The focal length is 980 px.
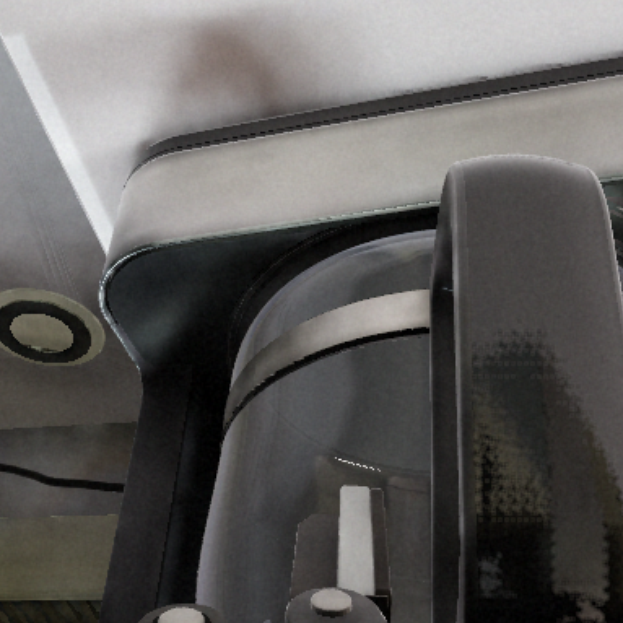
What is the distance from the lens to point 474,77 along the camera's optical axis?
0.962 ft

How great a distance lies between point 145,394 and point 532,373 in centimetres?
18.6

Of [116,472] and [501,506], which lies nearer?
[501,506]

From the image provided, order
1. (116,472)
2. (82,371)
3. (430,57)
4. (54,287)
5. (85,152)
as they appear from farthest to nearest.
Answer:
(116,472), (82,371), (54,287), (85,152), (430,57)

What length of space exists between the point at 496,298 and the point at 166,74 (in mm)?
160

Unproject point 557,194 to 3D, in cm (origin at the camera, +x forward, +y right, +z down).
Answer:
(19.0, 4.7, -2.2)

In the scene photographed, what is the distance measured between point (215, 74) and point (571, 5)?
10.3 cm

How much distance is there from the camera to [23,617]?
0.600 m

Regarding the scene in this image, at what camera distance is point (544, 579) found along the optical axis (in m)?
0.144

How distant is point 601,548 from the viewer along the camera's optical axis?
14.7 cm

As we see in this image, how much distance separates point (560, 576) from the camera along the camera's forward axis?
0.474ft

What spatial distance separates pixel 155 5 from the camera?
0.280 meters

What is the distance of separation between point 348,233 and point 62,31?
4.06 inches

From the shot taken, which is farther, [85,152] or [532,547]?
[85,152]

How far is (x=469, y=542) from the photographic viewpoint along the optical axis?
0.149 m

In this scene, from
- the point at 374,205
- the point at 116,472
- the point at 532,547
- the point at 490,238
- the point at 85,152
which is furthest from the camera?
the point at 116,472

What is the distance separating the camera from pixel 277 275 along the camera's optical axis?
0.293 m

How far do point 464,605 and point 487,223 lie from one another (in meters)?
0.074

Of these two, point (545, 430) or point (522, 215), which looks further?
point (522, 215)

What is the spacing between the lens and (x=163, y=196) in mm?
295

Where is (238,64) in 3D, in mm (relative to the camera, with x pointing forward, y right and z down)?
(294, -22, -73)

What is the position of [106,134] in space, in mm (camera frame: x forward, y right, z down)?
(317, -66, -57)

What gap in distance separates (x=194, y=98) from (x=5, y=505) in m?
0.486
